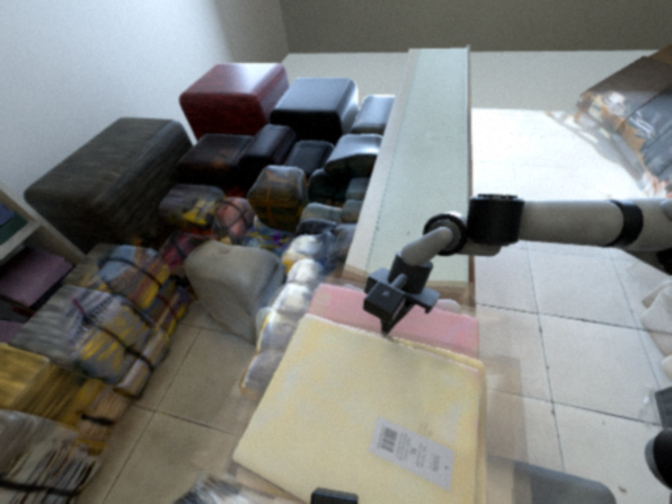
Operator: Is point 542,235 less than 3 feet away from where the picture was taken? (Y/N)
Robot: Y
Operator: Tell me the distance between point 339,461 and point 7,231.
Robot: 5.2 feet
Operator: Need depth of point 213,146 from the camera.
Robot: 5.5 feet
